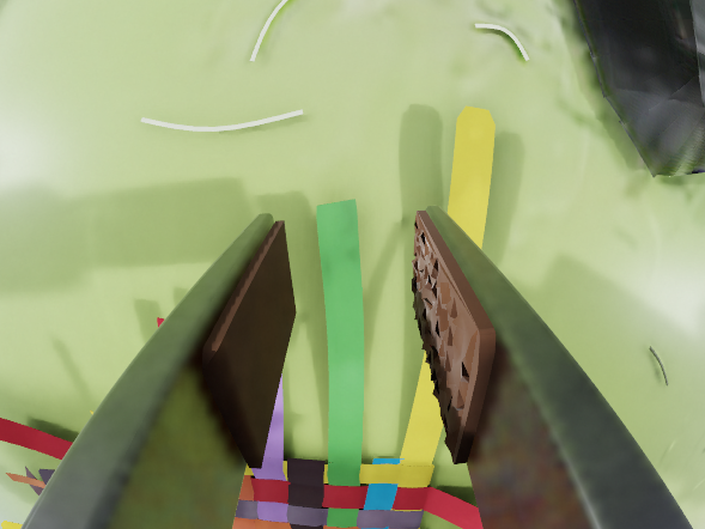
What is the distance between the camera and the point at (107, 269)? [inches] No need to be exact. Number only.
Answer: 5
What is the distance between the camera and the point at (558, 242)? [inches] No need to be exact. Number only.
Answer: 5
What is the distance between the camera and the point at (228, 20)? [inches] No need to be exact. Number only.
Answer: 5
